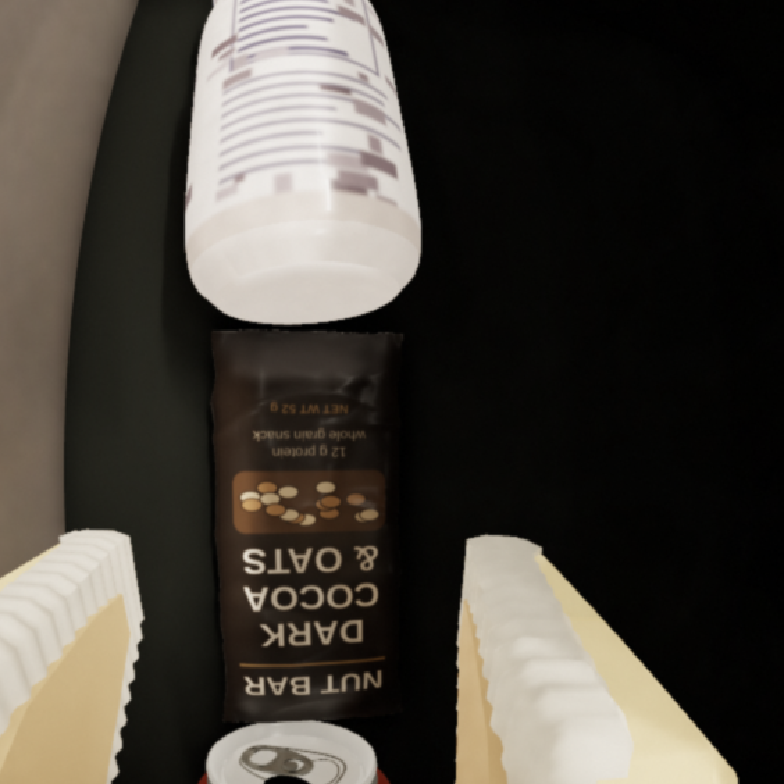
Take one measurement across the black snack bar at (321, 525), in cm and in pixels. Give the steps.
Real span ≈ 5.7 cm
Opposite edges: (215, 526), (398, 525)
Apparent span = √((398 − 215)² + (526 − 525)²) = 183 px
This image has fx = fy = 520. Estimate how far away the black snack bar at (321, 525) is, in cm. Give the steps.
Distance = focal length × real span ÷ apparent span = 520 × 5.7 ÷ 183 = 16.2 cm
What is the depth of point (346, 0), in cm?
12.2
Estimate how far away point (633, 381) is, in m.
0.195
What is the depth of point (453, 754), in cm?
17.3
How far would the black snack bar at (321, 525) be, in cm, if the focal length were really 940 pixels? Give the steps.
Distance = focal length × real span ÷ apparent span = 940 × 5.7 ÷ 183 = 29.3 cm
